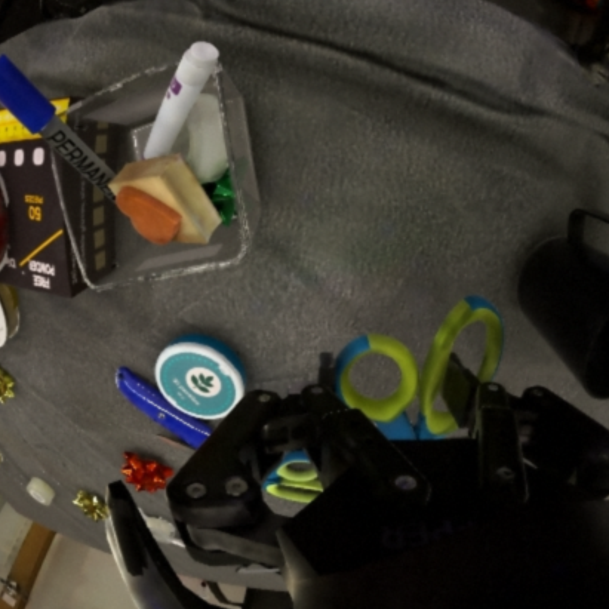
Prompt: What's the camera depth reading for the spot at x=36, y=145?
A. 9.4 centimeters
B. 14.8 centimeters
Response: B

Prompt: How far does the spot at x=102, y=474 sit from the beige block at x=188, y=218?
A. 42.4 centimeters
B. 21.0 centimeters
Response: A

Prompt: distance camera the spot at x=458, y=22
A. 13.9 centimeters
B. 19.7 centimeters
C. 28.0 centimeters
Response: A

Prompt: the black mug at x=599, y=326 further than 26 centimeters from cam
A. No
B. Yes
Response: A

Prompt: is the transparent container at x=116, y=254 nearer to camera compared to the spot at x=388, y=297
A. Yes
B. No
Response: A

Prompt: What's the camera depth reading for the beige block at x=188, y=218?
A. 4.8 centimeters
B. 7.3 centimeters
C. 11.0 centimeters
D. 16.6 centimeters
Response: D

Prompt: Which is more close to camera, the spot at x=102, y=421 or the spot at x=322, y=119?
A. the spot at x=102, y=421
B. the spot at x=322, y=119
Response: B

